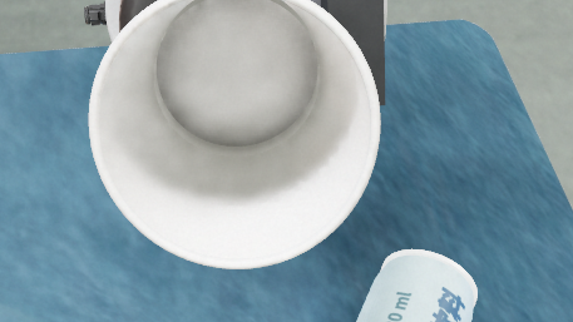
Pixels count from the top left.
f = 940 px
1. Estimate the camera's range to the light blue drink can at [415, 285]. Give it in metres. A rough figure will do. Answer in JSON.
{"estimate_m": 0.48}
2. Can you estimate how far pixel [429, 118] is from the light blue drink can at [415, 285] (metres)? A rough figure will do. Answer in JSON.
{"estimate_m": 0.19}
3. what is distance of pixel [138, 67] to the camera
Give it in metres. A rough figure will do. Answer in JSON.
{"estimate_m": 0.27}
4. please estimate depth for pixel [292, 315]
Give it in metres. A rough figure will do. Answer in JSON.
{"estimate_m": 0.53}
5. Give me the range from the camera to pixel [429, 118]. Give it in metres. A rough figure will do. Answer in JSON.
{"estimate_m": 0.64}
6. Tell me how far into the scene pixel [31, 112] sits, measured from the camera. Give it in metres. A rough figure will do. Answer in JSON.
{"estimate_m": 0.63}
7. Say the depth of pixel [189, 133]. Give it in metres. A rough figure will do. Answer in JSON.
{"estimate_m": 0.31}
